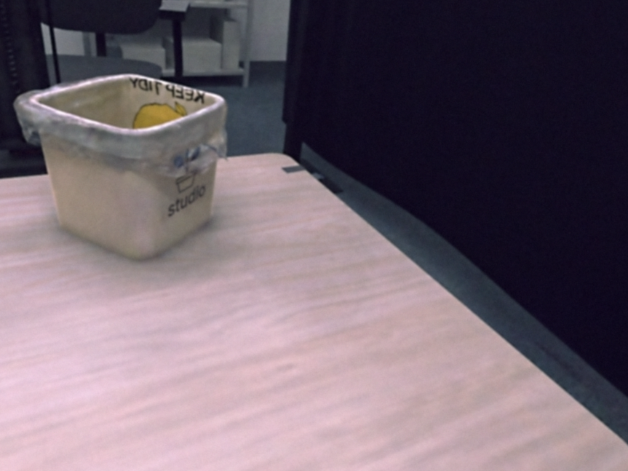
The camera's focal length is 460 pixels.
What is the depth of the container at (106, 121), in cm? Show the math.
Real size ≈ 20.7 cm
Opposite edges: (16, 114), (226, 131)
Apparent size = √((226 - 16)² + (131 - 114)²) = 211 px
Depth = focal length · real size / apparent size = 460 · 20.7 / 211 = 45.1 cm
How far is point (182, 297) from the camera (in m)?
0.445
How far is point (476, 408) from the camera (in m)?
0.363
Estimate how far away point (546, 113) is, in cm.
104.9
